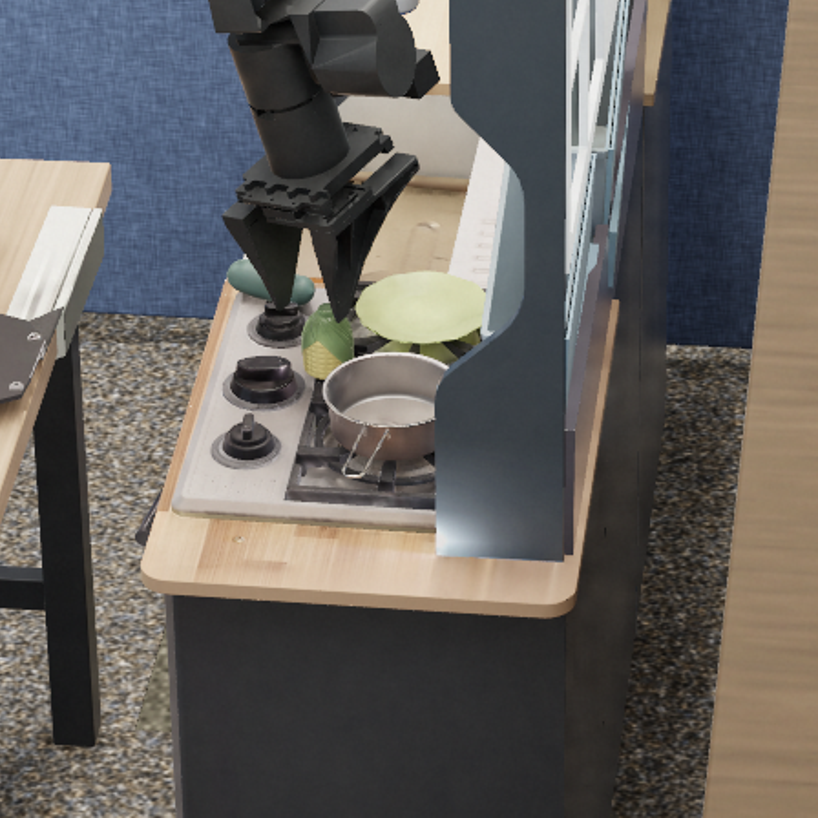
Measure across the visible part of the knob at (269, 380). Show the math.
True size ≈ 4.6 cm
Edges: (231, 380), (297, 380)
Apparent size = 297 − 231 = 66 px
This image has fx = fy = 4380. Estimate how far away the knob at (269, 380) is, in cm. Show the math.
Depth = focal length × true size / apparent size = 4380 × 4.6 / 66 = 305.3 cm
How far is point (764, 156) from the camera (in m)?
3.979
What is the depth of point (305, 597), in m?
2.895
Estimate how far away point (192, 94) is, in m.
4.034
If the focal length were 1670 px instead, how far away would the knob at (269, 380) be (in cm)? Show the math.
Depth = focal length × true size / apparent size = 1670 × 4.6 / 66 = 116.4 cm
